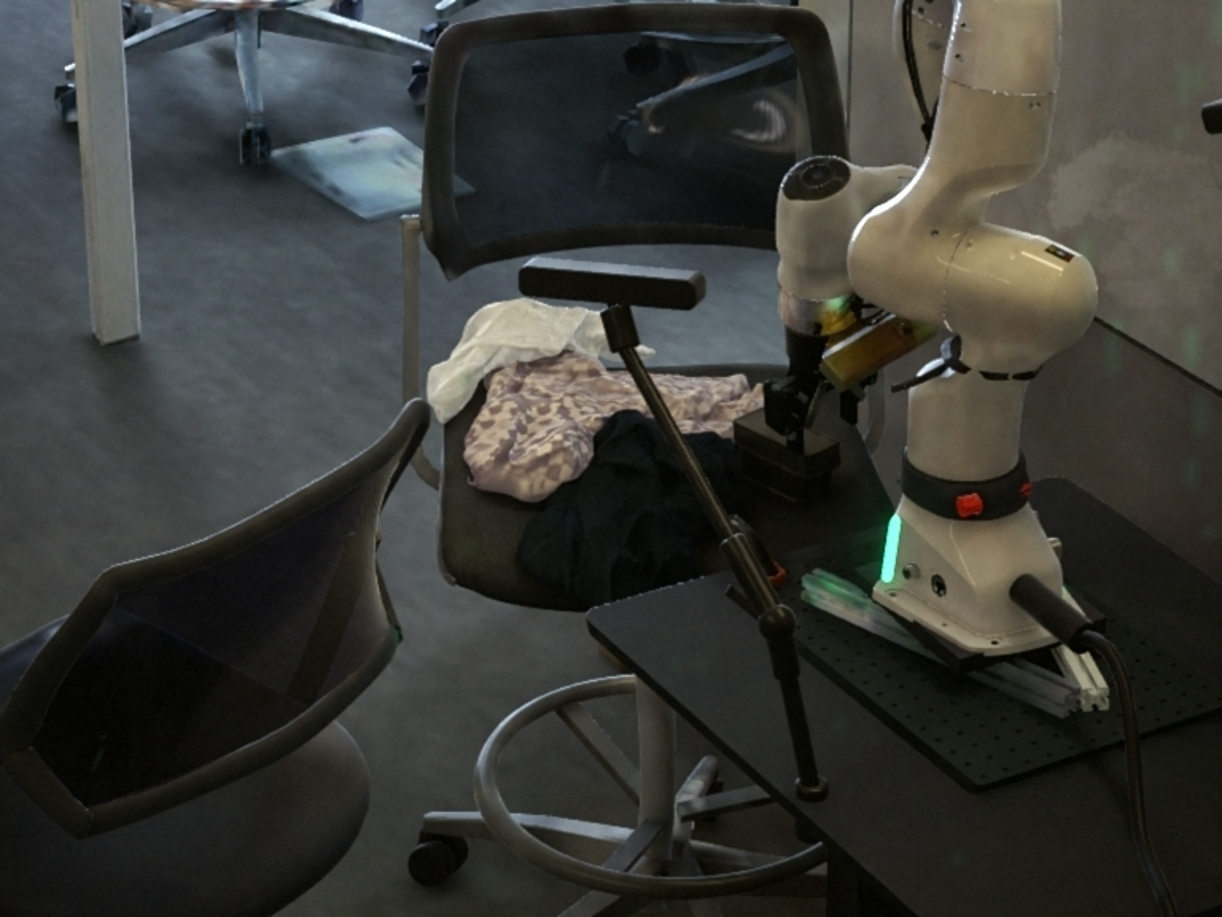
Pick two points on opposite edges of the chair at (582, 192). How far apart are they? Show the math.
True size ≈ 51.3 cm
Opposite edges: (399, 219), (849, 154)
Size in the image = √((849 - 399)² + (219 - 154)²) = 455 px
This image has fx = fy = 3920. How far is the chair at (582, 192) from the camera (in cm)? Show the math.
Distance = focal length × true size / size in the image = 3920 × 51.3 / 455 = 442.0 cm
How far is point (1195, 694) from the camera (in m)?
3.82
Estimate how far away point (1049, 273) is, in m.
3.70
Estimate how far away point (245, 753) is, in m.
3.47
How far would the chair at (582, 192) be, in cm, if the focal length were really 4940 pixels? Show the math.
Distance = focal length × true size / size in the image = 4940 × 51.3 / 455 = 557.0 cm
